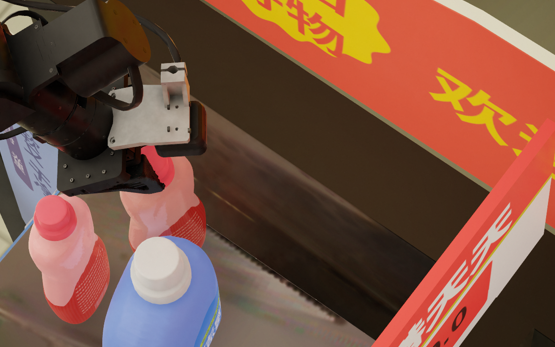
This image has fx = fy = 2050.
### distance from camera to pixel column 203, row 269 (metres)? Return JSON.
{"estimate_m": 1.8}

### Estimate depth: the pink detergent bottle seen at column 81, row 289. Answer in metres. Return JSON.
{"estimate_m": 1.8}

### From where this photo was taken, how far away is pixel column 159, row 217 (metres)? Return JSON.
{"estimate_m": 1.8}

